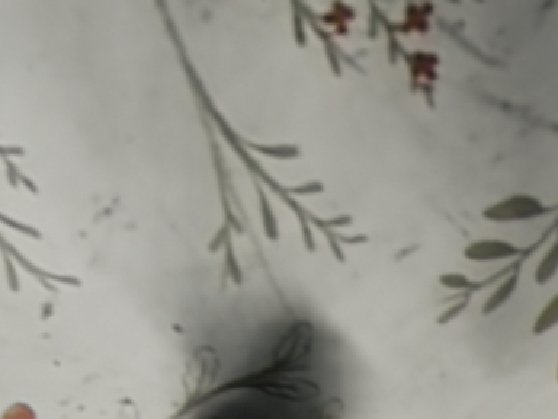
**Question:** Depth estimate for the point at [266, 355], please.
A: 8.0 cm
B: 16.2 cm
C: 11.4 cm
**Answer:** C: 11.4 cm

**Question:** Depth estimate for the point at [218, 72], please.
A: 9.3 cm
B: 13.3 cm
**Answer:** A: 9.3 cm

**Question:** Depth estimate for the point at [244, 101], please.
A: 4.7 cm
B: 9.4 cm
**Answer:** B: 9.4 cm

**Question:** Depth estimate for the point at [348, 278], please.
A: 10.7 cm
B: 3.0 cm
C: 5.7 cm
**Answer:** A: 10.7 cm

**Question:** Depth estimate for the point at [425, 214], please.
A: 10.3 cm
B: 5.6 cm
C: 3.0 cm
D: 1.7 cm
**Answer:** A: 10.3 cm

